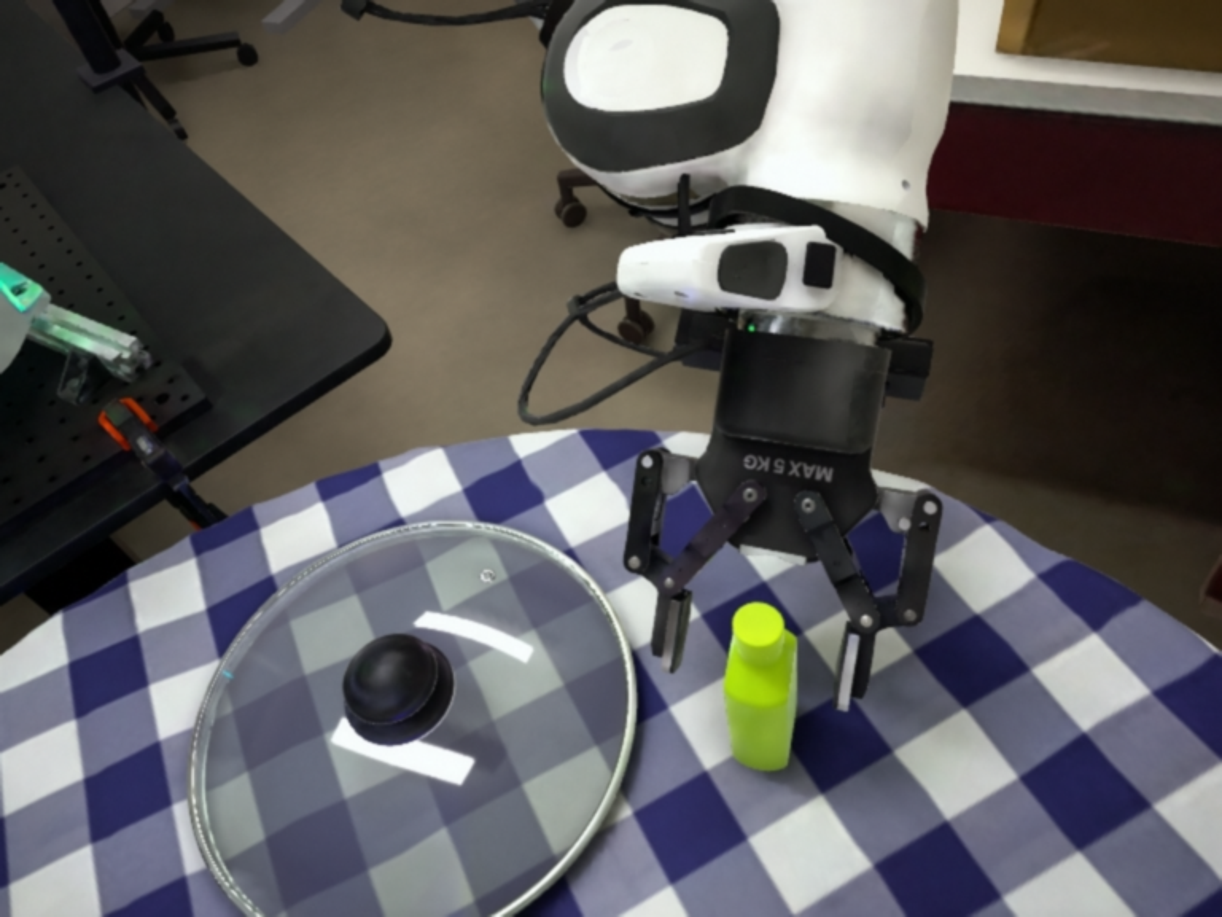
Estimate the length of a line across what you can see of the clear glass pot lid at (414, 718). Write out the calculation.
Real span ≈ 24.7 cm
Edge pixels: (196, 718), (636, 718)
Span in the image = 636 − 196 = 440 px
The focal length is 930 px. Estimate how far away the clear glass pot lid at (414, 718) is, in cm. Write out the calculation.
Depth = focal length × real span / span in the image = 930 × 24.7 / 440 = 52.2 cm
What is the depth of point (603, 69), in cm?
39.7
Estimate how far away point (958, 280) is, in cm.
173.5
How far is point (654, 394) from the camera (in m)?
1.655
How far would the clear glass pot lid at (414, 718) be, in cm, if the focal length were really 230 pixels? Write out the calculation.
Depth = focal length × real span / span in the image = 230 × 24.7 / 440 = 12.9 cm
